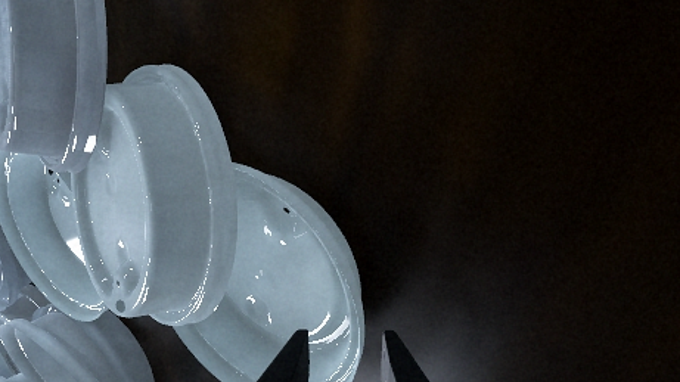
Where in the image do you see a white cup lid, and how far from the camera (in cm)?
(140,171), 10.2 cm

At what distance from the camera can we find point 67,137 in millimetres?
125

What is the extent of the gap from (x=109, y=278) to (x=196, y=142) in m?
0.06

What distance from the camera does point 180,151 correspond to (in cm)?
10.6

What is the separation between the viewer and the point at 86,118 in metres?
0.12

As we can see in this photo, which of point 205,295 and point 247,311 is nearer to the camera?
point 205,295

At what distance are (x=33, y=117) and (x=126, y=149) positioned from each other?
27 mm

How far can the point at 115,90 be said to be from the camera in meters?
0.11

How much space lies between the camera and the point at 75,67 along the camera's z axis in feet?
0.37

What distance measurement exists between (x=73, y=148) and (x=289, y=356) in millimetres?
95

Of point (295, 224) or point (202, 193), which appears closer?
point (202, 193)

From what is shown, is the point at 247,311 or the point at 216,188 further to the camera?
the point at 247,311

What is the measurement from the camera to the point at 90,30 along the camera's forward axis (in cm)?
10.7

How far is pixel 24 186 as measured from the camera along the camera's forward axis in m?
0.20

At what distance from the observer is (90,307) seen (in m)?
0.20

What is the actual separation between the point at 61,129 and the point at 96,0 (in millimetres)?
41

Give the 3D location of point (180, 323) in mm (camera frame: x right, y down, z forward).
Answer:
(-51, 42, 126)

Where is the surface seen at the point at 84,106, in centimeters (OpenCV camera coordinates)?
(-7.5, -2.5, 11.4)
